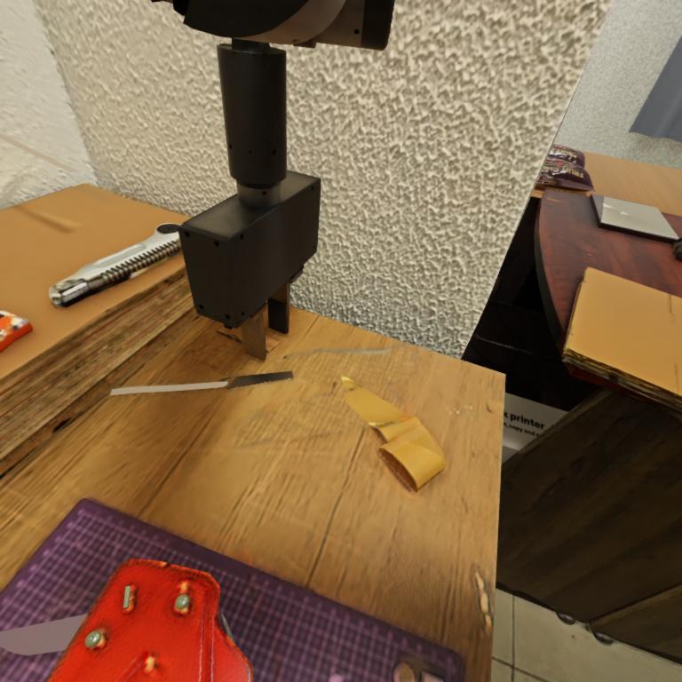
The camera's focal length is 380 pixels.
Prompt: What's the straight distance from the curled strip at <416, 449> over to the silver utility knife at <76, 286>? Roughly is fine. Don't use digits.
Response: thirteen inches

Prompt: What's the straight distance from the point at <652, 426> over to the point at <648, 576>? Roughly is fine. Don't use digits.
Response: seventeen inches

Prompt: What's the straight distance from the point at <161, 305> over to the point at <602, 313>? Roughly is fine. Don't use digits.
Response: twenty-three inches

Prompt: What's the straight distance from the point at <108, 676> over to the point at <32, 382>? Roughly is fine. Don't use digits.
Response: eight inches

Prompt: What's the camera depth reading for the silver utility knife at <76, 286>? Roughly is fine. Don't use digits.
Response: thirteen inches

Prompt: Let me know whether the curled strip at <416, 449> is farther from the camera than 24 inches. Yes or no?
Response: no

